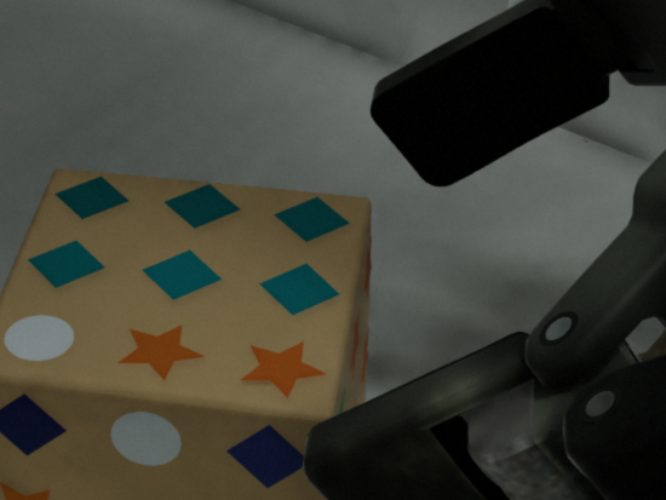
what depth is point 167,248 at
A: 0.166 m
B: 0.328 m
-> B: 0.328 m
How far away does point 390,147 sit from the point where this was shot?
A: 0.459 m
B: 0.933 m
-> A: 0.459 m
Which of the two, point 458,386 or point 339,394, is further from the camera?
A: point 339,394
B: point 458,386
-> A: point 339,394
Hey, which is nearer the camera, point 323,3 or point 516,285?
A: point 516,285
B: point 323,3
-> A: point 516,285
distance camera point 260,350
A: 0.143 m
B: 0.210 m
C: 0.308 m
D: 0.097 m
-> C: 0.308 m
